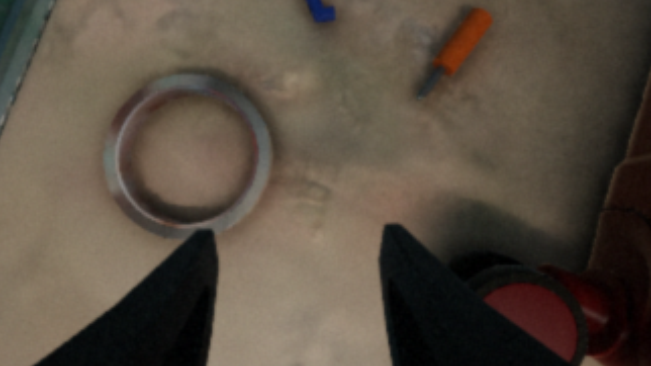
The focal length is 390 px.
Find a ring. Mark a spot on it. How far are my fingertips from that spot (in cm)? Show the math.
Where the fingertips would meet: pixel (299, 245), depth ≈ 10.1 cm
Ring: pixel (187, 85), depth ≈ 21.8 cm
Forward = object depth - fingertip depth = 21.8 - 10.1 = 11.7 cm
Right of the fingertips ≈ -6.4 cm
Down from the fingertips ≈ -6.5 cm
Total distance = √(forward² + right² + down²) = √(11.7² + (-6.4)² + (-6.5)²) = 14.8 cm
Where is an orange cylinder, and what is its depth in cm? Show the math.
Position in the image: (443, 61)
Opposite edges: (417, 101), (486, 10)
Size in pixels = √((486 - 417)² + (101 - 10)²) = 114 px
True size ≈ 6.3 cm
Distance from the camera = focal length · true size / size in pixels = 390 · 6.3 / 114 = 21.6 cm
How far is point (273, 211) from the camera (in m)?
0.227
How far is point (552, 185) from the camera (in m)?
0.223
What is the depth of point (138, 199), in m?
0.221
